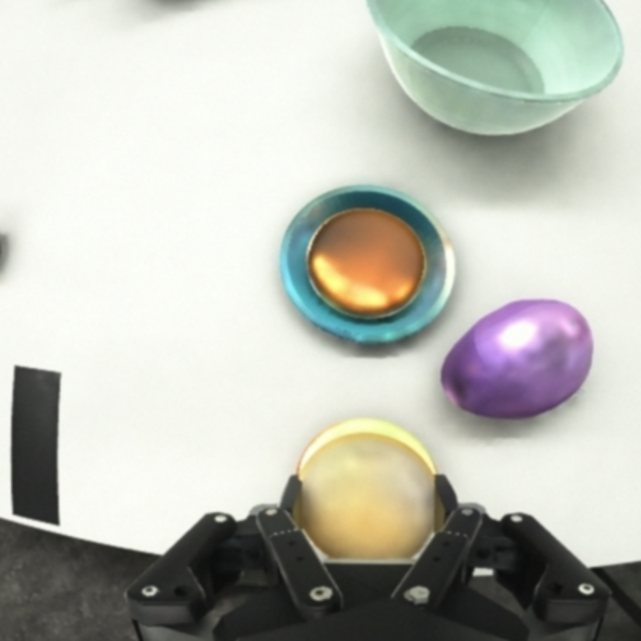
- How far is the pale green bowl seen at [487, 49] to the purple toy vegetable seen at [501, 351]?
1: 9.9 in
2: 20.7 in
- 1
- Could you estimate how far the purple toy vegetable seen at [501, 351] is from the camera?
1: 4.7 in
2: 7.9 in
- 2
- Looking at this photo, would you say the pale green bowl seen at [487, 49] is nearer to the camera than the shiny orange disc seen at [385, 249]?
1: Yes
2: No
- 2
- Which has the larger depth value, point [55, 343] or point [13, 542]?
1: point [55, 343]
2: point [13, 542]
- 2
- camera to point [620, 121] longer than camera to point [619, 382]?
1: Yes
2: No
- 1
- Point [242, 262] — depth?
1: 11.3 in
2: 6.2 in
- 1
